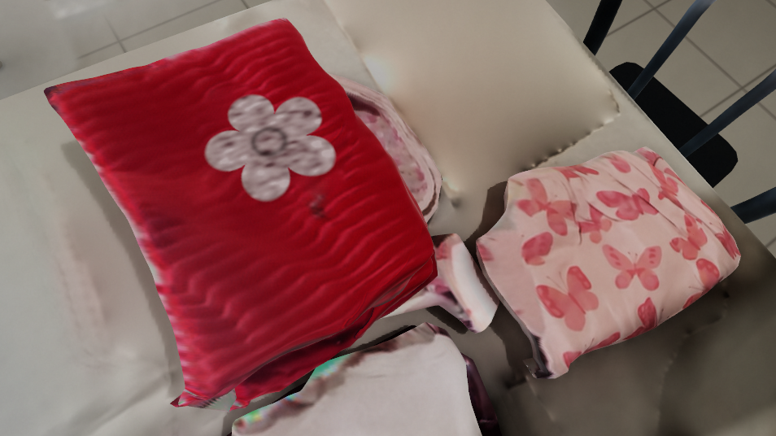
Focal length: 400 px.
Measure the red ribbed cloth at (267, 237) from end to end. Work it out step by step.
Real size: about 27.7 cm
Endpoints: (191, 49), (319, 365)
Size in the image = sqrt((319 - 191)^2 + (365 - 49)^2) = 341 px
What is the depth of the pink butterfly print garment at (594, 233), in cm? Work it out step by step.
Real size: about 17.5 cm
Endpoints: (560, 166), (645, 332)
Size in the image = sqrt((645 - 560)^2 + (332 - 166)^2) = 186 px
Distance from the camera = focal length * real size / size in the image = 400 * 17.5 / 186 = 37.6 cm
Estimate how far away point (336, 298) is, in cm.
25.9
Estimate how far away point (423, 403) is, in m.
0.316
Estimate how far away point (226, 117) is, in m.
0.319
